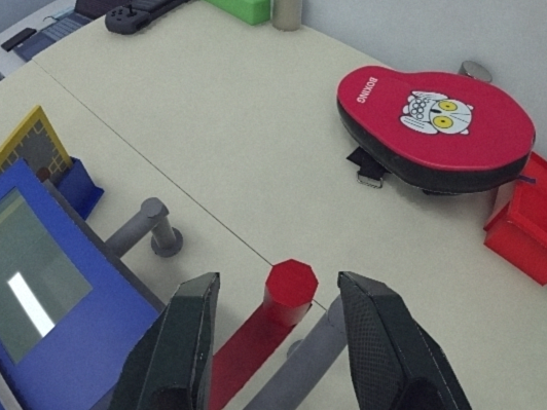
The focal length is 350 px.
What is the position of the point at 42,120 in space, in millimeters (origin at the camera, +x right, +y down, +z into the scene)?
(-214, -81, 275)

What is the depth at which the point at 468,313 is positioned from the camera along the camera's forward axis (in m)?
0.323

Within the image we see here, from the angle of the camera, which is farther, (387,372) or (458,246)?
(458,246)

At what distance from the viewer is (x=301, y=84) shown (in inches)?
19.70

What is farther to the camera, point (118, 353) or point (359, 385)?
point (118, 353)

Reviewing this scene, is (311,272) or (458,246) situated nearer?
(311,272)

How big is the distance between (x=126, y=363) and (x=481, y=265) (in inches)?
15.70

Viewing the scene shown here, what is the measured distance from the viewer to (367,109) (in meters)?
0.386

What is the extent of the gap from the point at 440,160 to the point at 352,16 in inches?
13.87

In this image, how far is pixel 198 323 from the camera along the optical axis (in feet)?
0.219

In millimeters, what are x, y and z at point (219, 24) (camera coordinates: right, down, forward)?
(-95, -340, 597)

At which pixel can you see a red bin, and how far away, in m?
[532, 226], 0.299 m

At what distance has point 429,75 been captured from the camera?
1.352 feet

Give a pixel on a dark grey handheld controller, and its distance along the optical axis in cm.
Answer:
(150, 3), 59.7 cm

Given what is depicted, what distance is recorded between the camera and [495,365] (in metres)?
0.292

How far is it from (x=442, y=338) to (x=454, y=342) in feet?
0.050

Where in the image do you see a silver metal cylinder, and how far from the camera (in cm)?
(282, 4), 54.2 cm

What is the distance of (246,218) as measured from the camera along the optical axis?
1.221 feet

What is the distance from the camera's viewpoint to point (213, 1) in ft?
2.065

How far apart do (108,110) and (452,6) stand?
0.518 m

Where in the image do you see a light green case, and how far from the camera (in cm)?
[250, 3], 55.2 cm
